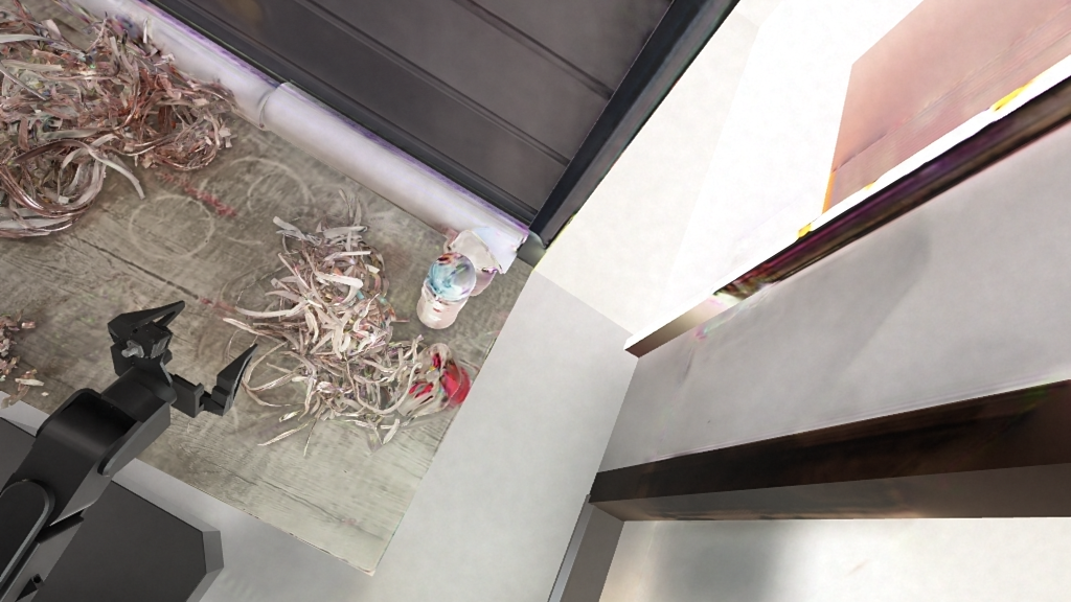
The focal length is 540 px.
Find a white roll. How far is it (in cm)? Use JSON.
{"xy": [413, 183], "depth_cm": 95.5}
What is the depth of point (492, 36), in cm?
71.3
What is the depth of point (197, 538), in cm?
117.4
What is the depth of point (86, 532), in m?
1.12
